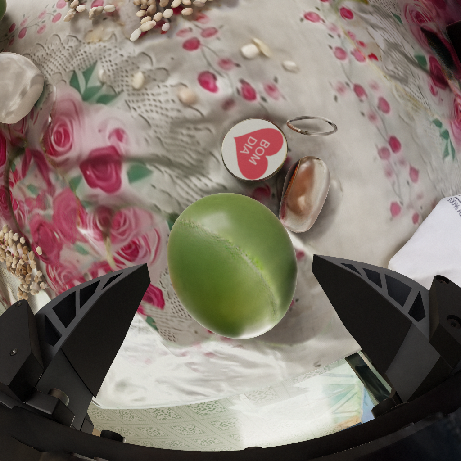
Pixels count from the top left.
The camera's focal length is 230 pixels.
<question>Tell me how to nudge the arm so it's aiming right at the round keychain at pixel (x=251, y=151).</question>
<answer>1.3 cm to the right, 6.4 cm up</answer>
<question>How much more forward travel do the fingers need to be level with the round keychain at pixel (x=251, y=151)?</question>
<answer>~2.8 cm</answer>
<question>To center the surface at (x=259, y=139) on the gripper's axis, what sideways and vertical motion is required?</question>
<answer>1.7 cm to the right, 7.1 cm up</answer>
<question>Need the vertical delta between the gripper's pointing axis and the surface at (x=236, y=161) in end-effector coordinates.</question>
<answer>5.8 cm up</answer>
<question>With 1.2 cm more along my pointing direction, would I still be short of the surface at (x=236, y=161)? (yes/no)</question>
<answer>yes</answer>
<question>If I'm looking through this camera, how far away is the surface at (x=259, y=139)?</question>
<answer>~12.1 cm</answer>
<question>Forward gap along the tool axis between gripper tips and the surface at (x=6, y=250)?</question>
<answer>~3.6 cm</answer>
